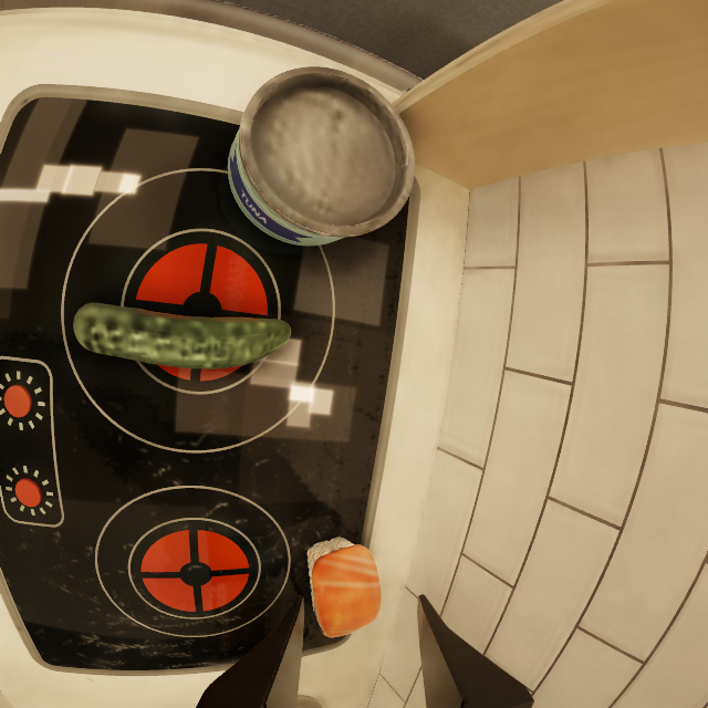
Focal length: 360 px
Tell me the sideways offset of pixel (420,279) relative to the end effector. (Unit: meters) right by 0.030
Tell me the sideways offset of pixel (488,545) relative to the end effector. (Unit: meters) right by 0.062
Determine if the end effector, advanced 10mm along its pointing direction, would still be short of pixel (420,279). yes
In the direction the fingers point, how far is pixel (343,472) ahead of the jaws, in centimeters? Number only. 1.5
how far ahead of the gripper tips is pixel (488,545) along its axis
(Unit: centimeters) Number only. 0.9
